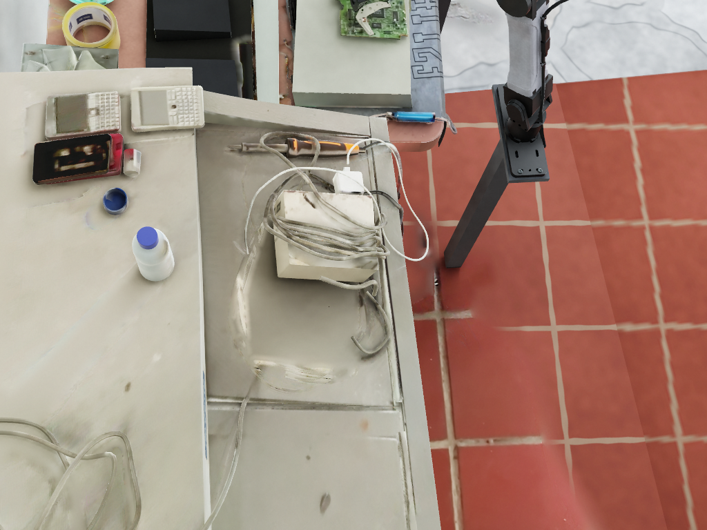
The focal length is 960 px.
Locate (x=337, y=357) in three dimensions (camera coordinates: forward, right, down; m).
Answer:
(1.552, -0.025, 0.148)

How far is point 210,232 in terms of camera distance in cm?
154.6

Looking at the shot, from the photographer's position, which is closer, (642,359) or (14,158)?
(14,158)

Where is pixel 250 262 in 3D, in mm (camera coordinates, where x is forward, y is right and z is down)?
(1553, -166, -4)

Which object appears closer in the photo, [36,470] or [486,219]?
[36,470]

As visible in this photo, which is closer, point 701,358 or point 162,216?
point 162,216

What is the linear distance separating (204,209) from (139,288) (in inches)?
7.99

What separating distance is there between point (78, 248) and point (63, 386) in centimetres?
20.7

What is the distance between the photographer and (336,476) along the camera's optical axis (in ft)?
4.897

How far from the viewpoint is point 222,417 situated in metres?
1.463

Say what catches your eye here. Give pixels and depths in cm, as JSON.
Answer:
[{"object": "white power strip box", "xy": [335, 253], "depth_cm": 149.4}, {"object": "yellow tape roll", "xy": [89, 12], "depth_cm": 184.4}, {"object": "blue cylinder", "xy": [412, 114], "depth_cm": 184.8}, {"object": "green circuit board", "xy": [391, 27], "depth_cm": 187.0}, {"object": "keyboard phone", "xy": [153, 100], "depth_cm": 149.3}]

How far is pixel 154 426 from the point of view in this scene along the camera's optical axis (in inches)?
53.24

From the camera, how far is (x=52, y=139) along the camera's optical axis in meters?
1.465

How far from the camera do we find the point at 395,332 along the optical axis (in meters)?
1.593

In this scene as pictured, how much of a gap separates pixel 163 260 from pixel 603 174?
1.640 m

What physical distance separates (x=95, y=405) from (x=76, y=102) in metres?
0.470

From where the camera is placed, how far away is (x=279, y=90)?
6.129ft

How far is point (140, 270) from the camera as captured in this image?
1.402 meters
